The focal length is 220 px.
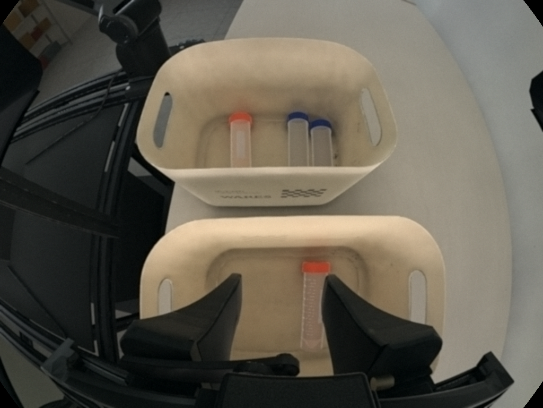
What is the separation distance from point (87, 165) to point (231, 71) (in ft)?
1.094

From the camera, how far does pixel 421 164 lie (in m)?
0.332

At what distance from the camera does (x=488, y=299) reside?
0.261 meters

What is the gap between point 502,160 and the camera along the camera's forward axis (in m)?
0.327

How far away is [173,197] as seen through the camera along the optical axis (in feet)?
1.032

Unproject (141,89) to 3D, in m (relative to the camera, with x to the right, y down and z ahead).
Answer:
(-0.246, -0.217, 0.336)

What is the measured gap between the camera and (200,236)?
0.626 ft

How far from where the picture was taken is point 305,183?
203mm

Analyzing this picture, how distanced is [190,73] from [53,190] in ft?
1.306

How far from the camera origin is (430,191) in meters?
0.319

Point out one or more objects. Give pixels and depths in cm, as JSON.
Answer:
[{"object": "blue capped tube", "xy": [295, 143], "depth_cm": 30.3}, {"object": "red capped tube", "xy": [238, 151], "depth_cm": 29.8}]

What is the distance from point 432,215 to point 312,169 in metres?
0.280

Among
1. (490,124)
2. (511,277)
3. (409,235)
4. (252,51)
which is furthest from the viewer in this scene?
(490,124)

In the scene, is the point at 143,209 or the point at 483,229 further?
the point at 143,209

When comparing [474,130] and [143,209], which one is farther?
[143,209]

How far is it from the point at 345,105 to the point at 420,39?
1.817ft

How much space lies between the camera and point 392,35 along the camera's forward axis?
0.447m

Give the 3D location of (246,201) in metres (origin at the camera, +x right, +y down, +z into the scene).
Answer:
(-0.030, -0.003, 0.274)
